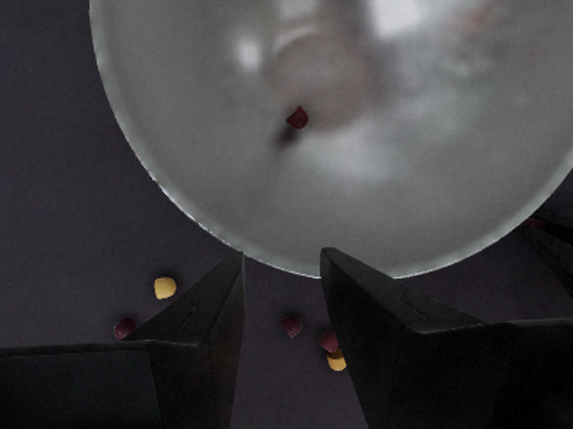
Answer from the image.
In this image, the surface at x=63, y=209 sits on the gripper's left.
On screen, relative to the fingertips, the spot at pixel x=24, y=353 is lower.
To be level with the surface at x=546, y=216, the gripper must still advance 0.10m.
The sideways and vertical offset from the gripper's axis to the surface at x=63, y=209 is 0.13m left and 0.02m down.
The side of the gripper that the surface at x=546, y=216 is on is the right.
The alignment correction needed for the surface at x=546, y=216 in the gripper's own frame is 0.18m right and 0.03m down.
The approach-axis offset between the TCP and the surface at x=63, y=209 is 0.12m.
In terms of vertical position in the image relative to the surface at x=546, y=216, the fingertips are further down.
